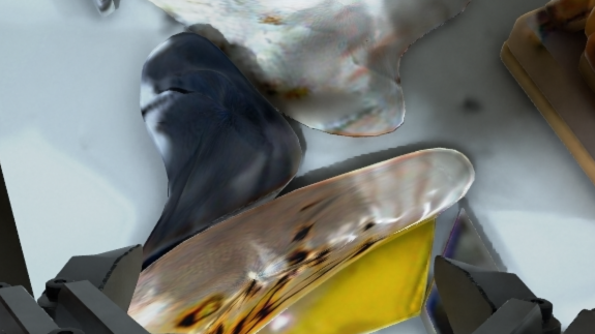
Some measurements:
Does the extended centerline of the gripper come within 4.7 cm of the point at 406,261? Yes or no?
No.
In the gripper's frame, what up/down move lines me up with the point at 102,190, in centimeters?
The up/down move of the end effector in its own frame that lines it up with the point at 102,190 is 1.6 cm down.
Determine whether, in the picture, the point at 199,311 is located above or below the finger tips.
In the picture, the point at 199,311 is below the finger tips.
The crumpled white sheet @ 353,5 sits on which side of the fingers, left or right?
To grasp the crumpled white sheet @ 353,5, the jaws have to slide right.
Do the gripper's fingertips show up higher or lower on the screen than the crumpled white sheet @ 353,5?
The gripper's fingertips are lower in the picture.
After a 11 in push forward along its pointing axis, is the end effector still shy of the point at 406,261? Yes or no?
No.
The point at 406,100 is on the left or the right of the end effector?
With respect to the fingers, the point at 406,100 is located on the right.
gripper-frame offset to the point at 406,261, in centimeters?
In the end effector's own frame, reaching the point at 406,261 takes a move of 5.8 cm right, 4.0 cm down and 11.8 cm forward.
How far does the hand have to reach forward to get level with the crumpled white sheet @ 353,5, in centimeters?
Along the gripper's pointing direction, the crumpled white sheet @ 353,5 lies ahead of the fingertips by 21.0 cm.
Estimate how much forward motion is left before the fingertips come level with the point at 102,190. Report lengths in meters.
The approach-axis offset between the TCP and the point at 102,190 is 0.147 m.
